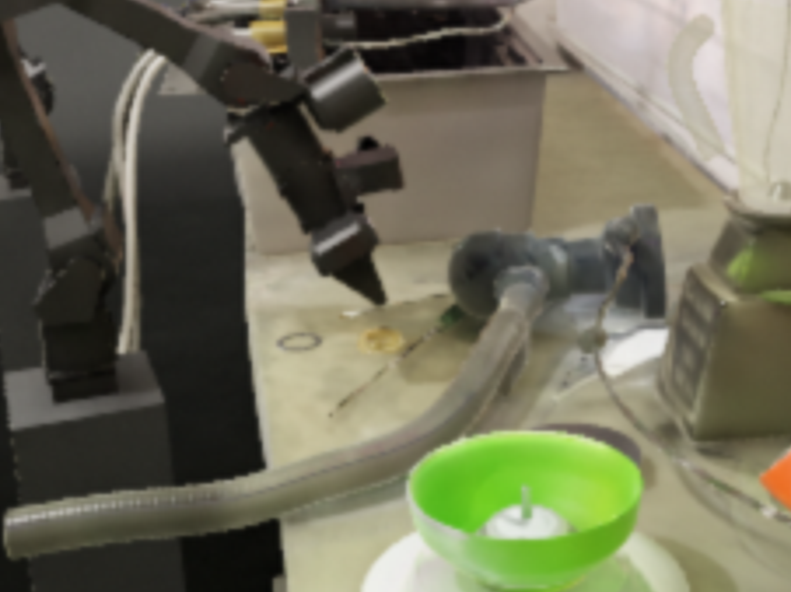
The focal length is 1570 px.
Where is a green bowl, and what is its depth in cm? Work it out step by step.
Pixel: (470, 495)
Opposite edges: (413, 513), (637, 513)
Size in the image = 637 - 413 = 224 px
Physical size ≈ 14.5 cm
Depth = focal length * physical size / size in the image = 1570 * 14.5 / 224 = 101.6 cm
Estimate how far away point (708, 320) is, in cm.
127.2
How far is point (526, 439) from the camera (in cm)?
113.9
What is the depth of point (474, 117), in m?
1.779
